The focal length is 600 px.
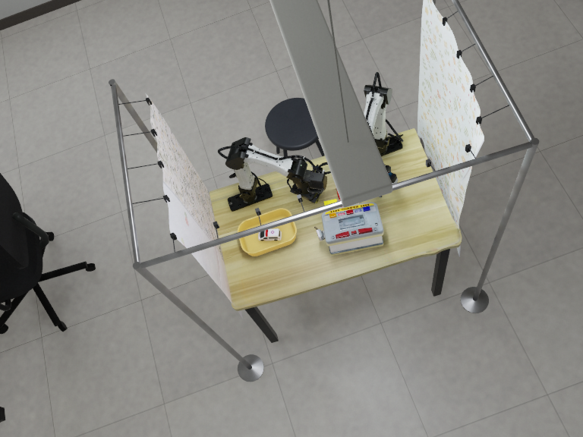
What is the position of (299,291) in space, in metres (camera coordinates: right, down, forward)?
(0.033, 0.302, 2.474)

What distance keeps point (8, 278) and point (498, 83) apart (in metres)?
2.484

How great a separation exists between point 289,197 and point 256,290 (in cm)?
44.9

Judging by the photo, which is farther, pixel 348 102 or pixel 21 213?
pixel 21 213

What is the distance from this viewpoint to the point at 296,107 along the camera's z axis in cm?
321.2

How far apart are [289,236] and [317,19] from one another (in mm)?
1449

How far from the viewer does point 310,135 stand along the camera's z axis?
312.2 centimetres

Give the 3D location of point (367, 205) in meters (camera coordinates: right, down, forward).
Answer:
(0.308, -0.051, 2.447)

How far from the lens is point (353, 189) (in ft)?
3.423

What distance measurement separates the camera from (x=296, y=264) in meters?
2.528

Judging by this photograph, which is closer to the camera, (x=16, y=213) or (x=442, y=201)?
(x=442, y=201)

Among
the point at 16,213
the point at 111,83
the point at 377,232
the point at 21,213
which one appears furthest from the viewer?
the point at 21,213

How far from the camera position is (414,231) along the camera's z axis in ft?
8.223

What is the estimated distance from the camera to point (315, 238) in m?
2.564

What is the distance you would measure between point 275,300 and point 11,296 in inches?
56.52

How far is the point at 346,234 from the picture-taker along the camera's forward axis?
2369 mm

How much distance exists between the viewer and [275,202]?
2.667 metres
